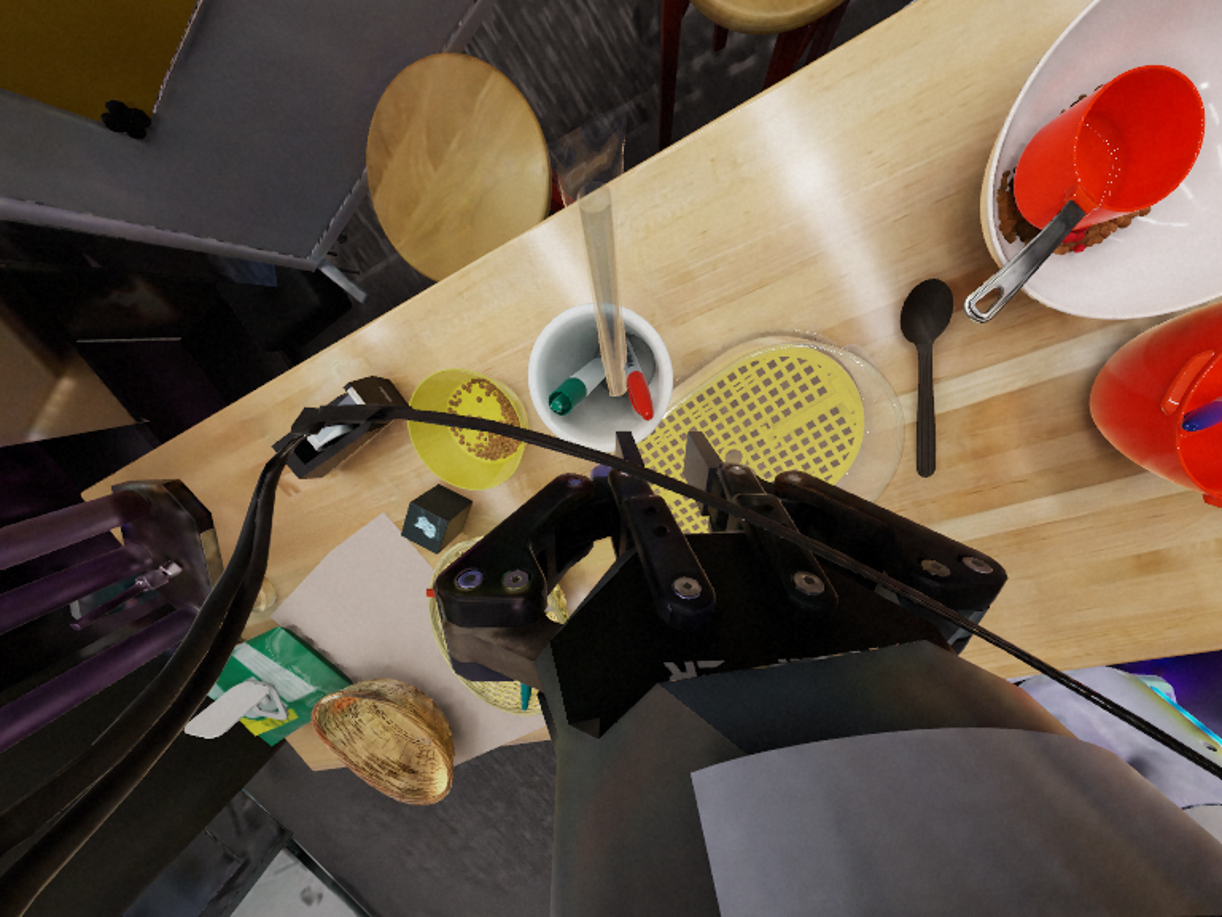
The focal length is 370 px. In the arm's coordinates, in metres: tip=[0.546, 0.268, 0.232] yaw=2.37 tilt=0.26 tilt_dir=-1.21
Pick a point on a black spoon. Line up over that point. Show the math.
Black spoon: at (926, 304)
Spot straight below the gripper: (668, 390)
Offset right in the picture ≈ 0.198 m
Offset up in the picture ≈ 0.075 m
Picture right, in the arm's axes = (cos(yaw), sin(yaw)) = (cos(2.37), sin(2.37)) = (-0.717, 0.697)
Picture up, in the arm's axes = (-sin(yaw), cos(yaw)) = (-0.697, -0.717)
Move = offset right · picture right + offset up · picture up = 0.198 · (-0.717, 0.697) + 0.075 · (-0.697, -0.717) = (-0.194, 0.084) m
New position = tip + move = (0.546, 0.268) + (-0.194, 0.084) = (0.352, 0.352) m
Length of the move = √((-0.194)² + 0.084²) = 0.211 m
Lined up to begin with (within 0.02 m)? 0.211 ≥ 0.02, so no
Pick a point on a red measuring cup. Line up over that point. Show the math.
Red measuring cup: at (1092, 148)
Spot straight below the gripper: (668, 390)
Offset right in the picture ≈ 0.257 m
Offset up in the picture ≈ 0.166 m
Picture right, in the arm's axes = (cos(yaw), sin(yaw)) = (cos(2.37), sin(2.37)) = (-0.717, 0.697)
Picture up, in the arm's axes = (-sin(yaw), cos(yaw)) = (-0.697, -0.717)
Move = offset right · picture right + offset up · picture up = 0.257 · (-0.717, 0.697) + 0.166 · (-0.697, -0.717) = (-0.300, 0.060) m
New position = tip + move = (0.546, 0.268) + (-0.300, 0.060) = (0.246, 0.328) m
Length of the move = √((-0.300)² + 0.060²) = 0.306 m
Lined up to begin with (within 0.02 m)? 0.306 ≥ 0.02, so no
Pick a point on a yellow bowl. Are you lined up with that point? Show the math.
Yellow bowl: at (430, 437)
Spot straight below the gripper: (668, 390)
Offset right in the picture ≈ -0.242 m
Offset up in the picture ≈ -0.054 m
Picture right, in the arm's axes = (cos(yaw), sin(yaw)) = (cos(2.37), sin(2.37)) = (-0.717, 0.697)
Picture up, in the arm's axes = (-sin(yaw), cos(yaw)) = (-0.697, -0.717)
Move = offset right · picture right + offset up · picture up = -0.242 · (-0.717, 0.697) + (-0.054) · (-0.697, -0.717) = (0.211, -0.130) m
New position = tip + move = (0.546, 0.268) + (0.211, -0.130) = (0.757, 0.138) m
Length of the move = √(0.211² + (-0.130)²) = 0.248 m
Lined up (within 0.02 m)? 0.248 ≥ 0.02, so no
